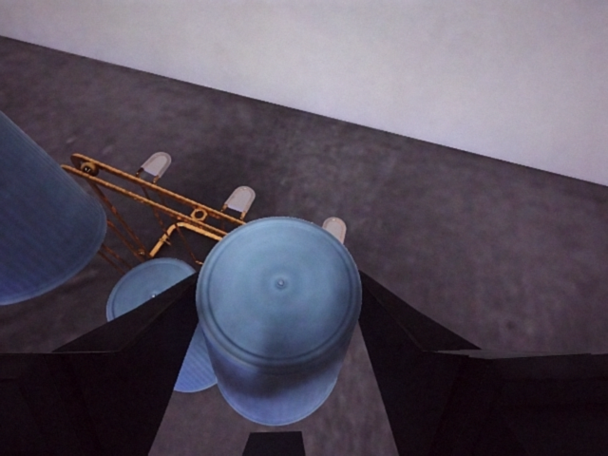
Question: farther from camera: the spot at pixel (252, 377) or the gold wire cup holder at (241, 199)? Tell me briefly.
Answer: The gold wire cup holder at (241, 199), I'd say.

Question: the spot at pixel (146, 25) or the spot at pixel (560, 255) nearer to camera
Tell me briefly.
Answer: The spot at pixel (560, 255), by the look of it.

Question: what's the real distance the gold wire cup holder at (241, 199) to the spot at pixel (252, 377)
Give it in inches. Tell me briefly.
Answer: Around 6.4 inches, point to point.

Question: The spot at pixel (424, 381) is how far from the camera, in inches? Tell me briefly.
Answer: Depth: 3.0 inches.

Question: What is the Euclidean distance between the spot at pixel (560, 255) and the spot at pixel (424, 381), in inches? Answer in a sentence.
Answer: They're about 18.0 inches apart.

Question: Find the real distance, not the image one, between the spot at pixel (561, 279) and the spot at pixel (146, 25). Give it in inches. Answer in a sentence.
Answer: That's roughly 28.3 inches.

